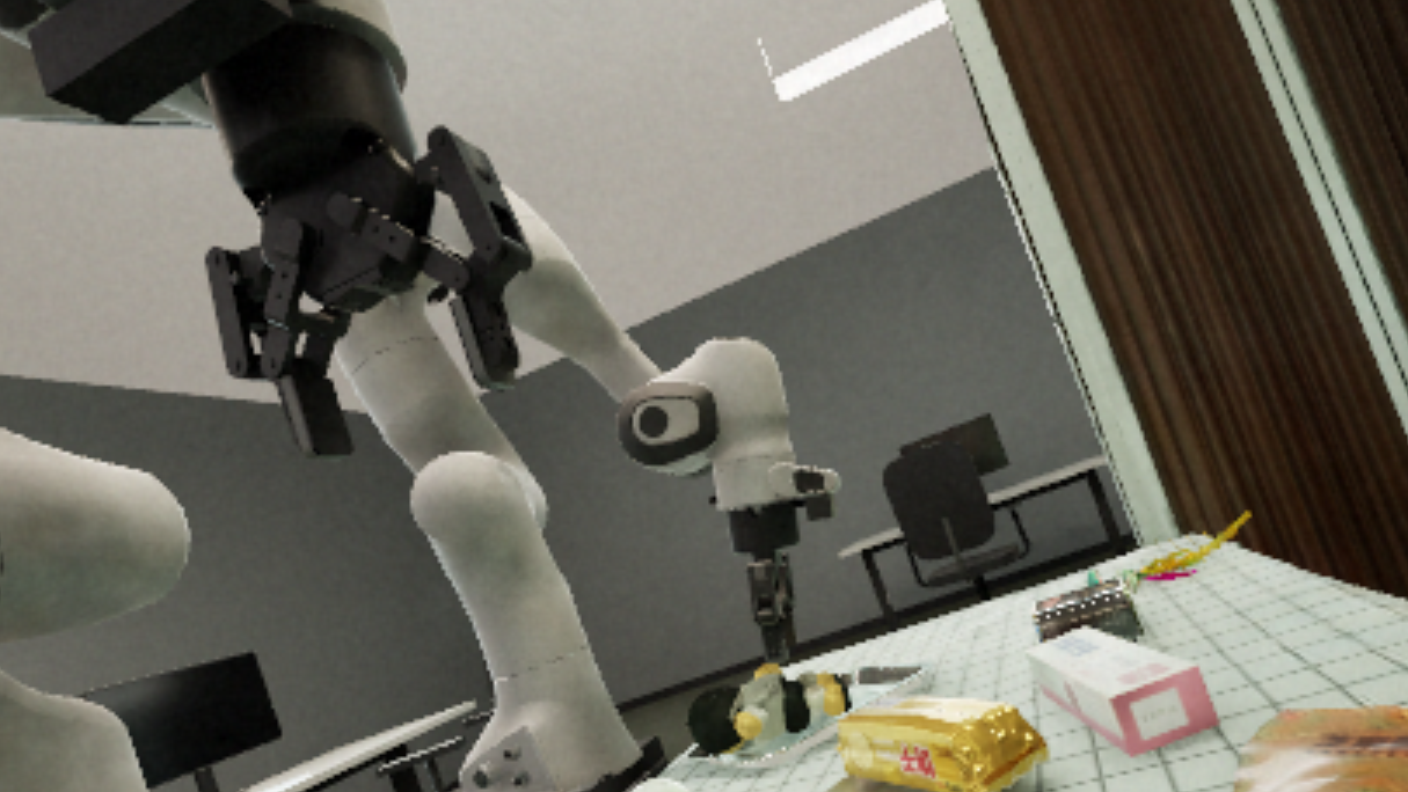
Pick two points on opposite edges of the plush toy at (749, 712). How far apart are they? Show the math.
True size: about 16.8 cm
Edge pixels: (691, 738), (837, 674)
Size in the image = sqrt((837 - 691)^2 + (738 - 674)^2) = 159 px
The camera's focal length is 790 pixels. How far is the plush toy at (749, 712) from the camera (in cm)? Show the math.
Depth = focal length * true size / size in the image = 790 * 16.8 / 159 = 83.5 cm
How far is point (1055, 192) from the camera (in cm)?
116.0
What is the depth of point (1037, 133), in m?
1.148
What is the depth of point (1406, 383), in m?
0.706
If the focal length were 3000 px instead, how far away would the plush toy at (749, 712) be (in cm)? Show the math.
Depth = focal length * true size / size in the image = 3000 * 16.8 / 159 = 317.0 cm
